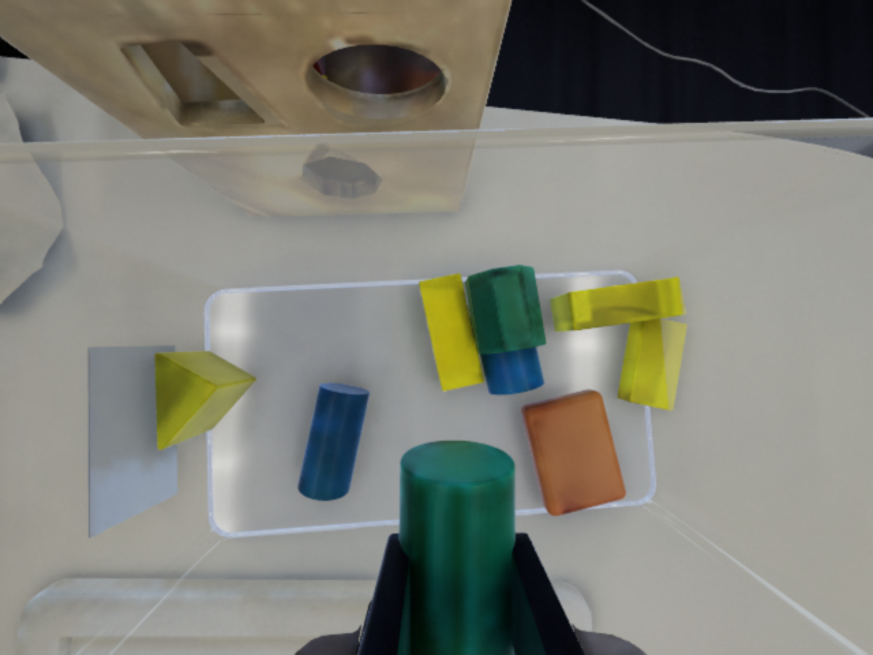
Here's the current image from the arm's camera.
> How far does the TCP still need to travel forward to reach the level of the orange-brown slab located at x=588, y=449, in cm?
About 10.5 centimetres.
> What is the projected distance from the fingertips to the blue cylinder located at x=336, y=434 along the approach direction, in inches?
About 3.5 inches.
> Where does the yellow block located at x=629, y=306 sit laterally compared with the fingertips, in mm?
Right: 106 millimetres.
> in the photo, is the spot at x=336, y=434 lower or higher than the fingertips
Higher.
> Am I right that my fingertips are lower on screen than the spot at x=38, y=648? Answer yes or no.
No.
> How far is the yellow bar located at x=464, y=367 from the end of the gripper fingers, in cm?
About 10.4 centimetres.
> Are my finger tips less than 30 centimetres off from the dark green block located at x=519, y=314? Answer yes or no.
Yes.
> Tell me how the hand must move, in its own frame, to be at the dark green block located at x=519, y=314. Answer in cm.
Right: 3.8 centimetres, then up: 7.6 centimetres, then forward: 7.9 centimetres.
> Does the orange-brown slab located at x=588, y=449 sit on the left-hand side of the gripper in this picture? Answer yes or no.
No.
